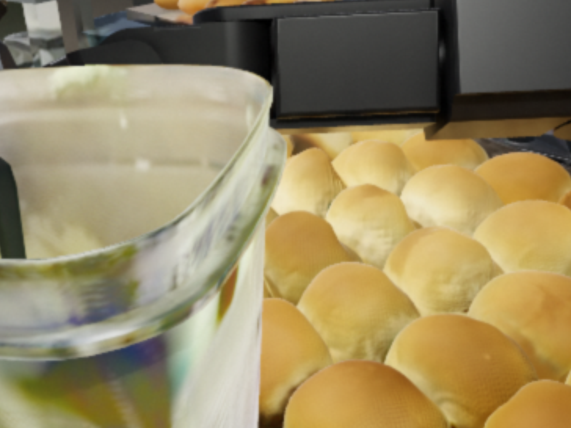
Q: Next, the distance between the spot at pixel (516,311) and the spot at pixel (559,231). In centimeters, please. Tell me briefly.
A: I get 11.3 centimeters.
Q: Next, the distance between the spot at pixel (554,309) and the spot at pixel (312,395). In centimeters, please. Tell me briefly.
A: I get 15.2 centimeters.
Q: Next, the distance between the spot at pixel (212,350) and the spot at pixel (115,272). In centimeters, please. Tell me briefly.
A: I get 6.2 centimeters.
